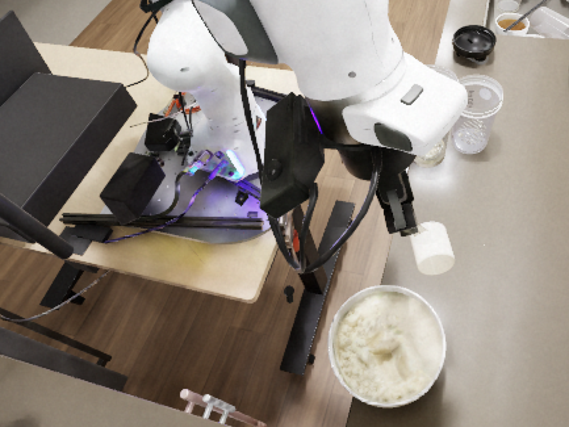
<question>Let me know whether the powder at (x=393, y=326) is farther from the camera than 1000 millimetres. Return a boolean.</question>
<answer>false</answer>
<question>Which is closer: the scoop at (x=430, y=259), the surface at (x=291, y=199)?</question>
<answer>surface at (x=291, y=199)</answer>
<question>Range to the surface at (x=9, y=45) (mm)? Digits only.</question>
<answer>1257</answer>
<question>How far away does the surface at (x=40, y=298) sit from the point where this was shot (mm)? Digits only.</question>
<answer>2047</answer>
<question>Where along the depth axis is the surface at (x=25, y=105), counting from the camera (mm)? Digits only.</question>
<answer>1269</answer>
